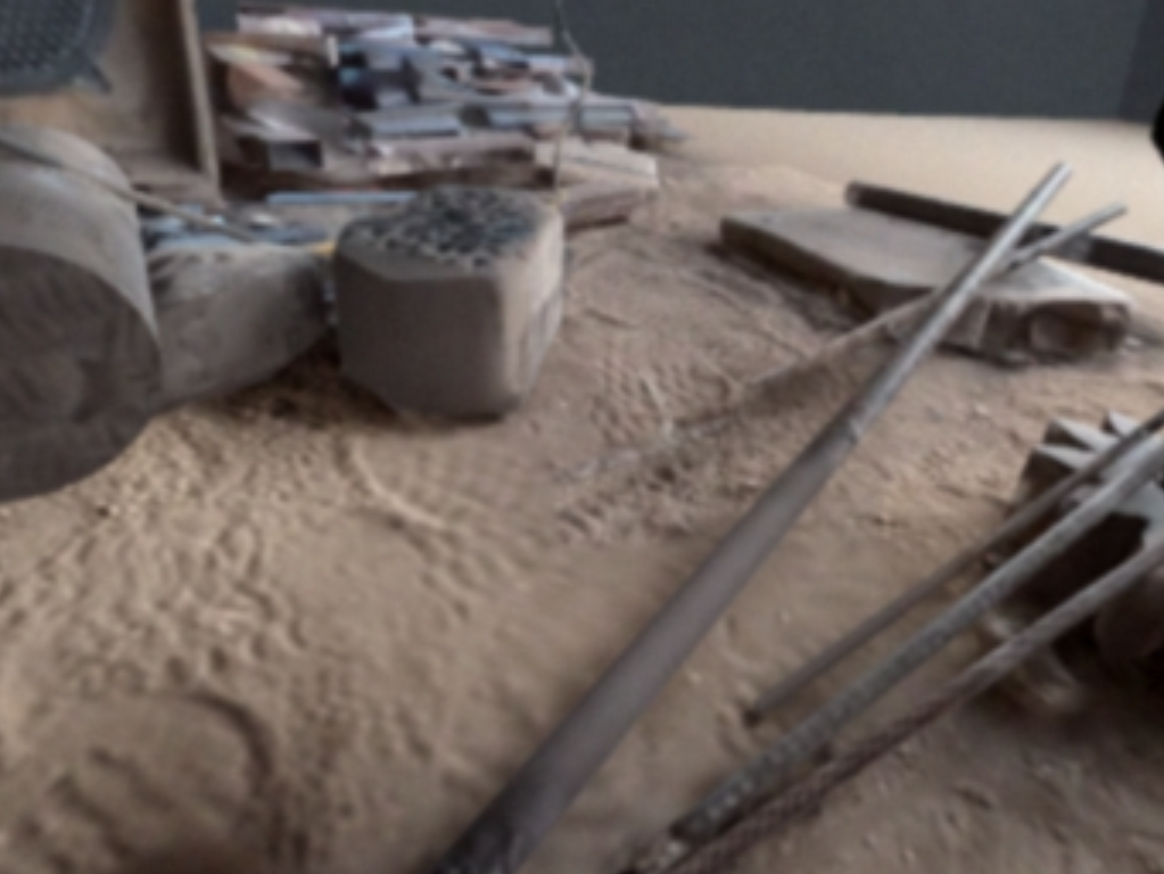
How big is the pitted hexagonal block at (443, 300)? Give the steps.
Real size ≈ 16.6 cm
Opposite edges: (334, 300), (558, 300)
Size in pixels = 558 - 334 = 224 px
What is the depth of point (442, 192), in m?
0.616
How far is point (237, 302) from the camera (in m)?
0.464
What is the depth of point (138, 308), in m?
0.302
